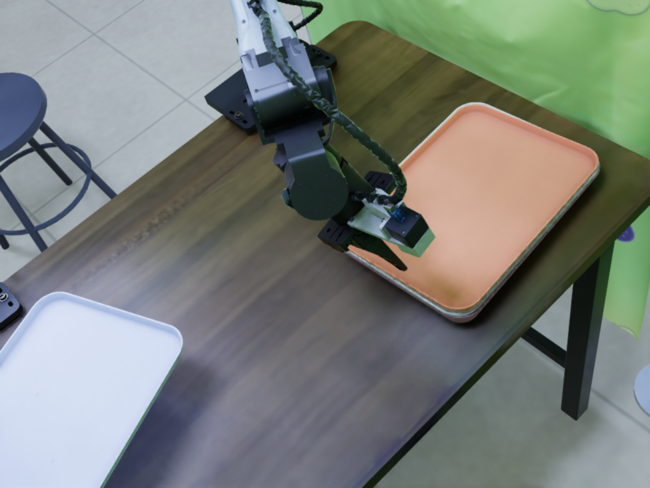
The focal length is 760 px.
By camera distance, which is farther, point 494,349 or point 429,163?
point 429,163

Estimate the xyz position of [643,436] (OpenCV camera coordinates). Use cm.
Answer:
(64.2, 38.7, 153.4)

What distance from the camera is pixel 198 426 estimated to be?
91.9 cm

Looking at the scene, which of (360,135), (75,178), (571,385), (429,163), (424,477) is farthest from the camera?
(75,178)

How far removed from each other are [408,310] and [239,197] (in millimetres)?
327

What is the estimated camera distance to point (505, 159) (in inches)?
40.56

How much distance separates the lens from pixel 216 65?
253.1 cm

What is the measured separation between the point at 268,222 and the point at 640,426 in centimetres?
94.5

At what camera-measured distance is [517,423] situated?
5.256ft

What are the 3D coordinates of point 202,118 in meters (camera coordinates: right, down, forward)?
(-0.384, -0.394, 2.387)

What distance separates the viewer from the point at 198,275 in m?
1.058

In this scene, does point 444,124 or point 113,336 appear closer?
point 113,336

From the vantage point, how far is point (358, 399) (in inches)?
35.30

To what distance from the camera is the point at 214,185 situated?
115.6cm

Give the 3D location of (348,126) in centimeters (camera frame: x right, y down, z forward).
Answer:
(2.0, -10.0, 65.1)

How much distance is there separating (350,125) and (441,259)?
341 millimetres

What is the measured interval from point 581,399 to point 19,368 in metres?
1.072

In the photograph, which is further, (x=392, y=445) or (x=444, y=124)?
(x=444, y=124)

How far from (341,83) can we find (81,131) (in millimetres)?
1487

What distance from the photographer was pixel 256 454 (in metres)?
0.882

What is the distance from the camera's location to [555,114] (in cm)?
110.0

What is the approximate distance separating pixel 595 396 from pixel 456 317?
2.791ft

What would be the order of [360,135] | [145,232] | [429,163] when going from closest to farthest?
[360,135], [429,163], [145,232]
